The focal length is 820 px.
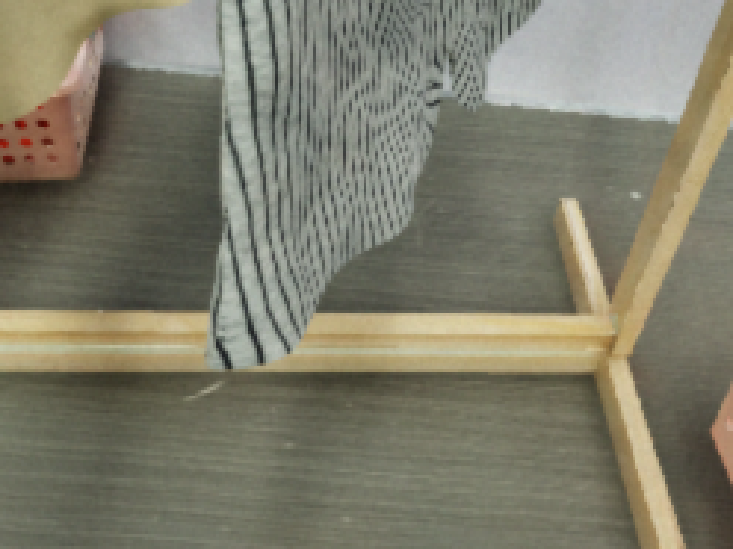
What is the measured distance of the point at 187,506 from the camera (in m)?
0.426

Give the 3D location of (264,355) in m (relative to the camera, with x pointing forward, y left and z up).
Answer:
(0.209, 0.026, -0.021)

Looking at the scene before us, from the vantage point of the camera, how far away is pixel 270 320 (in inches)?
8.15

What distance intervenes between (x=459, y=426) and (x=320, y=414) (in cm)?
8.0

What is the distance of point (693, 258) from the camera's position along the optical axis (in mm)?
577

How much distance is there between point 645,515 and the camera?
0.416 meters

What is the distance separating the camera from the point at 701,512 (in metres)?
0.438

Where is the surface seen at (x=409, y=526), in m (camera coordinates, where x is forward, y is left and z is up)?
(0.424, -0.022, -0.130)

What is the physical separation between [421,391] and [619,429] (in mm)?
114

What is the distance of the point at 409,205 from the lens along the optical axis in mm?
303

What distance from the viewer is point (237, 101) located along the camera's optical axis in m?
0.172

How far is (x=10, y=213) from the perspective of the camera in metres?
0.573
